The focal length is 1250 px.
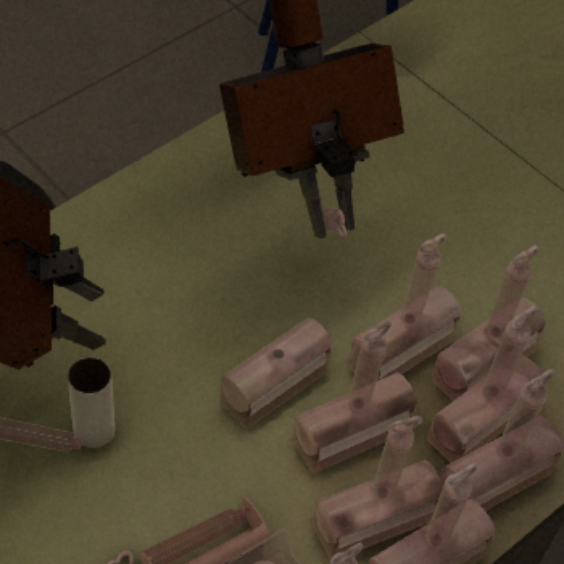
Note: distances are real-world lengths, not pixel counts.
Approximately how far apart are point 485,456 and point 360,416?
121 millimetres

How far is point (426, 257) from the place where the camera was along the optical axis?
117.4 cm

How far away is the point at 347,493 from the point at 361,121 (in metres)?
0.342

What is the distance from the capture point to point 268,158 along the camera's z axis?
3.764 feet

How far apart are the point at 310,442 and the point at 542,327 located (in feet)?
0.914

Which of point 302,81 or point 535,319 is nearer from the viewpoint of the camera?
point 302,81

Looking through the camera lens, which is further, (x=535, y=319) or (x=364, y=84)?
(x=535, y=319)

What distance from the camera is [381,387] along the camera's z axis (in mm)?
1211

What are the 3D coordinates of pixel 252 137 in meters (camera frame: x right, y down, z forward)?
(-0.027, -0.130, 1.137)

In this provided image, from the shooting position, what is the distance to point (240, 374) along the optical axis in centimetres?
120.6

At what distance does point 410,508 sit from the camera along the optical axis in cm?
114.7

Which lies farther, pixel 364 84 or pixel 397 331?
pixel 397 331

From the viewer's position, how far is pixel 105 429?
46.97 inches

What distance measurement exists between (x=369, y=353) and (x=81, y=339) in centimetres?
25.8

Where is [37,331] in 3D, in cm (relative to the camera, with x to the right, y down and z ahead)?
(-20.5, 4.1, 103.8)

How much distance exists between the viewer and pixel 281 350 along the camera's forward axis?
1229mm

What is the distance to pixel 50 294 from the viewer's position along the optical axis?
1.074 metres

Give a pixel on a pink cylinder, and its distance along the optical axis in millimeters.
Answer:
(405, 501), 1142 millimeters
